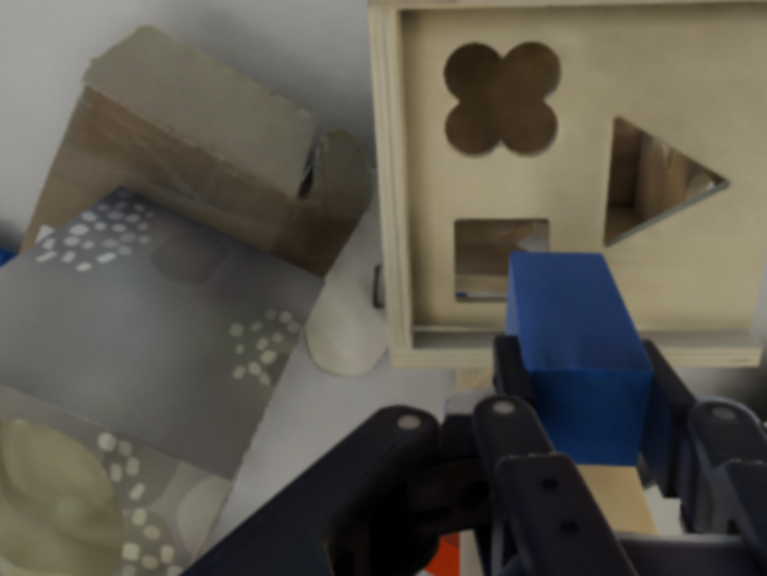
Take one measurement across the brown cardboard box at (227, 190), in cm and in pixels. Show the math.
True size ≈ 14.6 cm
Edge pixels: (65, 132), (351, 234)
Size in the image = √((351 − 65)² + (234 − 132)²) = 304 px
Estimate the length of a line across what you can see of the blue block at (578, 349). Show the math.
True size ≈ 6.5 cm
Edge pixels: (542, 253), (623, 466)
Size in the image = √((623 − 542)² + (466 − 253)²) = 228 px
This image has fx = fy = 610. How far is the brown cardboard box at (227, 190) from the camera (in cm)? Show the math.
Depth = focal length × true size ÷ size in the image = 610 × 14.6 ÷ 304 = 29.3 cm
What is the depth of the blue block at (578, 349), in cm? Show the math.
Depth = focal length × true size ÷ size in the image = 610 × 6.5 ÷ 228 = 17.4 cm
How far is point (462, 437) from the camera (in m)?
0.118
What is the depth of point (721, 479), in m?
0.096
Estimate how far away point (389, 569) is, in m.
0.108
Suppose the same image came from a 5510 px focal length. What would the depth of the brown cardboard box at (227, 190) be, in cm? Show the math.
Depth = focal length × true size ÷ size in the image = 5510 × 14.6 ÷ 304 = 264.6 cm
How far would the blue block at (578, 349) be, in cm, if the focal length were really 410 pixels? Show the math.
Depth = focal length × true size ÷ size in the image = 410 × 6.5 ÷ 228 = 11.7 cm
